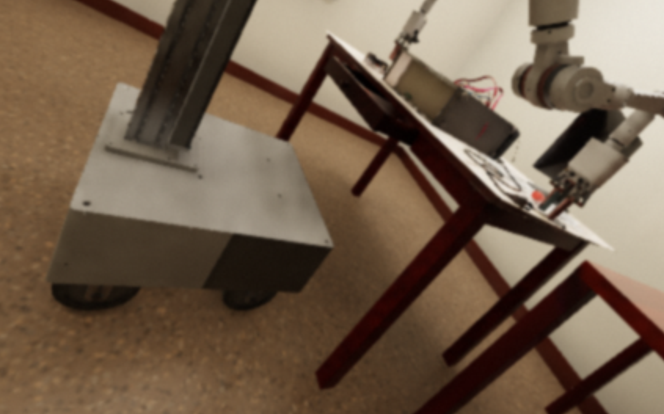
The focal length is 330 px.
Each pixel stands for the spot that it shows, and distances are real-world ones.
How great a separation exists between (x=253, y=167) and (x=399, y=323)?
36.24 inches

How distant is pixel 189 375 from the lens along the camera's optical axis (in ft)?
3.012

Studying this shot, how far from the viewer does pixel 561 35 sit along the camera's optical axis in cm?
41.4

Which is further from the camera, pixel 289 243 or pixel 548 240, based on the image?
pixel 548 240

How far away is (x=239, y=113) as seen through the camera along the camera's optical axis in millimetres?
2226

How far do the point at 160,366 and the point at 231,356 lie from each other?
0.560 feet

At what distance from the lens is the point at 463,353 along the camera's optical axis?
1.361 metres

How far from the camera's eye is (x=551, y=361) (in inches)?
70.82

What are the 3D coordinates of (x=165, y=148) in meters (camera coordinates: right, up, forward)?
(-0.399, 0.154, 0.865)

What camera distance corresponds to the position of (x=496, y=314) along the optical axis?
1262mm

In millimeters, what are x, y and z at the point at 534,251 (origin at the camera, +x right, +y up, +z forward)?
(1326, -282, 2016)

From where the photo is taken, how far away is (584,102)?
1.372ft

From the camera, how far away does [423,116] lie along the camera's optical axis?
3.132 ft

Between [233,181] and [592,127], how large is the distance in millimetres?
1046

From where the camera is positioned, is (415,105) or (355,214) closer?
(415,105)

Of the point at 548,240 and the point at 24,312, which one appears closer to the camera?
the point at 24,312

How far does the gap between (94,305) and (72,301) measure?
44 millimetres
